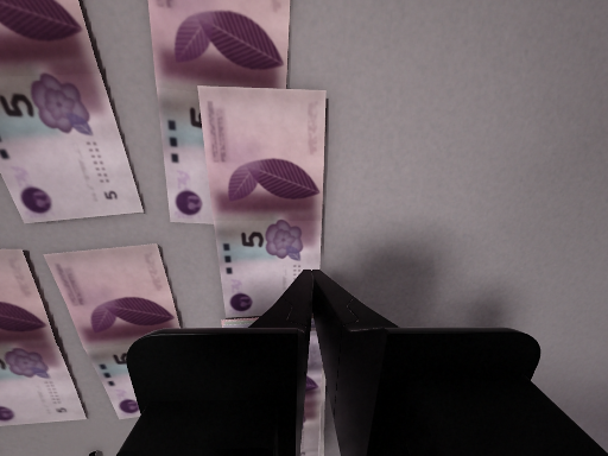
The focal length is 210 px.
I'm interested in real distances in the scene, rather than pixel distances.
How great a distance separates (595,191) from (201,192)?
0.255 m

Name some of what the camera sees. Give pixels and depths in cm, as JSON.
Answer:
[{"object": "purple banknote", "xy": [253, 124], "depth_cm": 11.0}]

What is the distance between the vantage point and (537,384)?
194 millimetres

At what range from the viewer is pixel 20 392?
148mm

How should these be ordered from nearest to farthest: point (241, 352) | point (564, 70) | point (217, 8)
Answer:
point (241, 352) → point (217, 8) → point (564, 70)

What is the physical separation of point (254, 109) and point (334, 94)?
0.141ft

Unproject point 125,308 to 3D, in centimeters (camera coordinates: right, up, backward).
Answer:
(-11.4, -5.1, -13.7)

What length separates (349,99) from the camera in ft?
0.379

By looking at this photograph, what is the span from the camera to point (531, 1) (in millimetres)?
110

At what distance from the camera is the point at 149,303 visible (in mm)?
137

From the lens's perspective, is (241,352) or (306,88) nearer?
(241,352)

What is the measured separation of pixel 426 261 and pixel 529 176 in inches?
3.23

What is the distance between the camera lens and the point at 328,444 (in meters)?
0.193

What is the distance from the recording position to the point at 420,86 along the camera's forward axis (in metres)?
0.117

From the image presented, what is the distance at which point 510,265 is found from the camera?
15.5 centimetres

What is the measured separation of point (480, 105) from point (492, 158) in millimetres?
33

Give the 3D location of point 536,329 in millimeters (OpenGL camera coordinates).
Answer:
(189, -83, -175)

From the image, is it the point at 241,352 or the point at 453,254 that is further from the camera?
the point at 453,254
